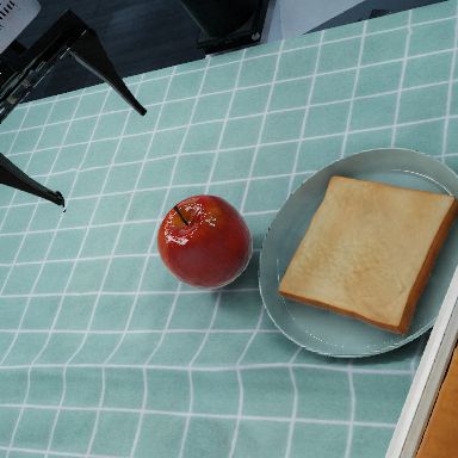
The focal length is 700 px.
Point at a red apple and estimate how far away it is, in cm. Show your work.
Pixel: (221, 242)
Edges: (171, 208), (238, 275)
Apparent size = √((238 − 171)² + (275 − 208)²) = 95 px
Actual size ≈ 7.8 cm
Depth = focal length × actual size / apparent size = 700 × 7.8 / 95 = 57.5 cm
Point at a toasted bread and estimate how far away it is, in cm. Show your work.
Pixel: (360, 242)
Edges: (340, 314), (396, 187)
Apparent size = √((396 − 340)² + (314 − 187)²) = 139 px
Actual size ≈ 11.1 cm
Depth = focal length × actual size / apparent size = 700 × 11.1 / 139 = 55.9 cm
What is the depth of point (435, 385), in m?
0.31
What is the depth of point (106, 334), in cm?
64.3
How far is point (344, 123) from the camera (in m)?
0.64
